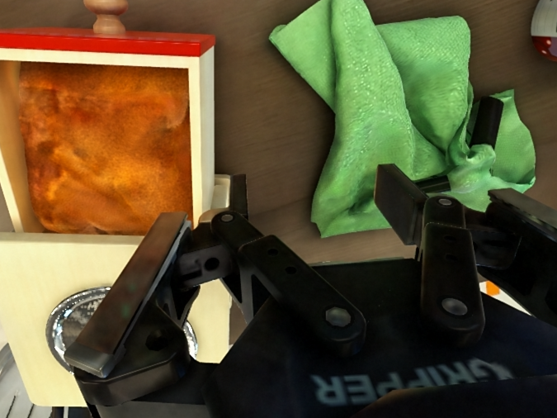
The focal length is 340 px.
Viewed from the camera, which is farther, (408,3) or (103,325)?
(408,3)

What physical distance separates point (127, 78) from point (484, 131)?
0.819ft

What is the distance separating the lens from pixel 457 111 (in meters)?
0.257

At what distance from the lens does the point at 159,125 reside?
196 mm

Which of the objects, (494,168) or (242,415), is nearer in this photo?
(242,415)

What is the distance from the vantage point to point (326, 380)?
0.071 meters

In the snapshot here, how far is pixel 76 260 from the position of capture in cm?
19.4

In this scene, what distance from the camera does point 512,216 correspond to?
0.386 ft

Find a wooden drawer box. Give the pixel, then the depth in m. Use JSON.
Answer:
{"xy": [25, 290], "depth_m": 0.201}

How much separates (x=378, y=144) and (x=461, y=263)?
19.0cm

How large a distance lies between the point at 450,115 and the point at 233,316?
11.09 inches

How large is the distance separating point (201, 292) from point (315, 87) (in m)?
0.166

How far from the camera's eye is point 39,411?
600 millimetres

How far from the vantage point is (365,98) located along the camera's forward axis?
0.236m

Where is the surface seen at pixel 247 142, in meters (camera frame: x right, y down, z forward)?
(-0.027, -0.056, 0.282)

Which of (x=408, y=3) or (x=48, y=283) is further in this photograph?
(x=408, y=3)

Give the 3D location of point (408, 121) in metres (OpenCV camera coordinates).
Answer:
(0.092, -0.064, 0.252)

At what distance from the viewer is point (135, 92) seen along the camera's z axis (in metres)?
0.189
